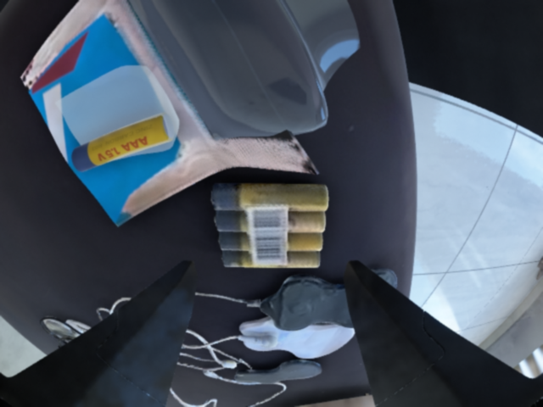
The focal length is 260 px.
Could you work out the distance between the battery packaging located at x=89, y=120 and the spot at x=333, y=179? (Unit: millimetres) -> It's about 97 millimetres.
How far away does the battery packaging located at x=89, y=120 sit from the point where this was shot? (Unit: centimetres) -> I'd say 7.4 centimetres.
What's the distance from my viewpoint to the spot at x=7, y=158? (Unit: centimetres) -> It's 8.7 centimetres away.
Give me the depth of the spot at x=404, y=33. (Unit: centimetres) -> Estimated at 23.7 centimetres.
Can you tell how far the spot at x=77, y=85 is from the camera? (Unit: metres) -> 0.071 metres, roughly.
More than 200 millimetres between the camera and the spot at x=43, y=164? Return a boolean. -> false
